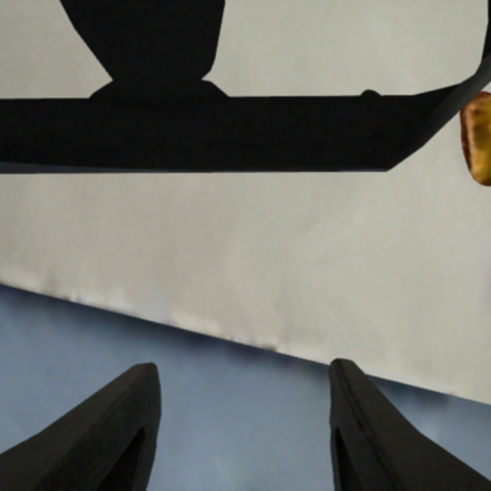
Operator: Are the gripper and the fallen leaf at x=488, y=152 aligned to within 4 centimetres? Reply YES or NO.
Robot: NO
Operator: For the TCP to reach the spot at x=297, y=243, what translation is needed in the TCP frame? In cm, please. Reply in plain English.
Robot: Relative to the jaws and in their own frame, the spot at x=297, y=243 is 1.6 centimetres to the right, 0.4 centimetres up and 6.8 centimetres forward.
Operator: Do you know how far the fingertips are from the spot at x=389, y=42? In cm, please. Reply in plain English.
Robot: The separation between the fingertips and the spot at x=389, y=42 measures 14.5 centimetres.
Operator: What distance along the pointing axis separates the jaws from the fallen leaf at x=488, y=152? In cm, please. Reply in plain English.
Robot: The approach-axis offset between the TCP and the fallen leaf at x=488, y=152 is 8.5 centimetres.
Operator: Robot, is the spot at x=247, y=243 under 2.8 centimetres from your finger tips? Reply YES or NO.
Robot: NO
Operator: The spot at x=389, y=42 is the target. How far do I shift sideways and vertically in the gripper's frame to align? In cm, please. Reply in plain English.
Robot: To line the gripper up with the spot at x=389, y=42 in its own frame, it should move 5.4 centimetres to the right and 7.0 centimetres up.
